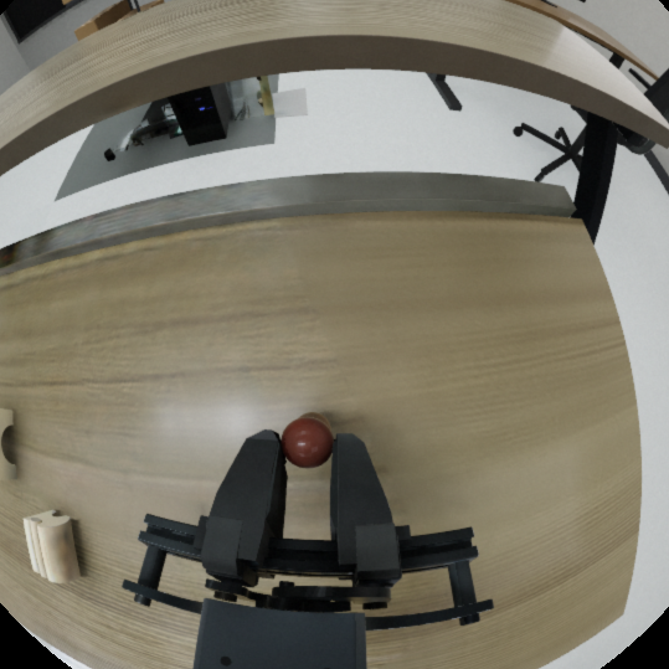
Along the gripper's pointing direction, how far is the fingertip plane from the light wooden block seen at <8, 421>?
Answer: 9mm.
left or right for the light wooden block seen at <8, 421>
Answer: Left.
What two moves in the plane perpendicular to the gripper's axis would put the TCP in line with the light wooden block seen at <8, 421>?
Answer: Left by 272mm / down by 59mm.
